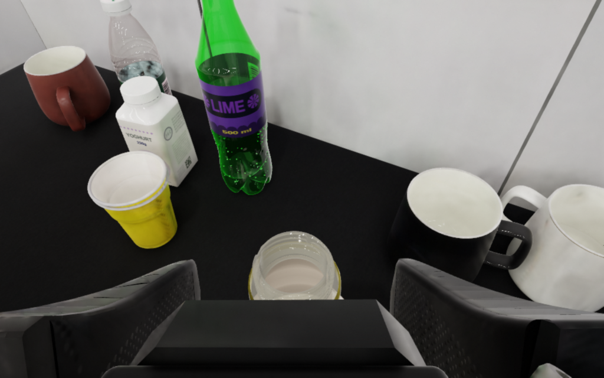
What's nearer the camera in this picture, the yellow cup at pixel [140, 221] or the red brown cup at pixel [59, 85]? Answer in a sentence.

In the comparison between the yellow cup at pixel [140, 221] and the red brown cup at pixel [59, 85], the closer to the camera is the yellow cup.

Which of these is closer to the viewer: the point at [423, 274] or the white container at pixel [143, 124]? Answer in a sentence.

Of the white container at pixel [143, 124] and the point at [423, 274], the one nearer the lens is the point at [423, 274].

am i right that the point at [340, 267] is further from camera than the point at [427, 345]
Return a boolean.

True

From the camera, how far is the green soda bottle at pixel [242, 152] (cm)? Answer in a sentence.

The estimated depth of the green soda bottle at pixel [242, 152] from the camera is 41.0 cm.

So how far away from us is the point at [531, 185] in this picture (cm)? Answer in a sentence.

The camera depth at the point at [531, 185] is 42.5 cm.

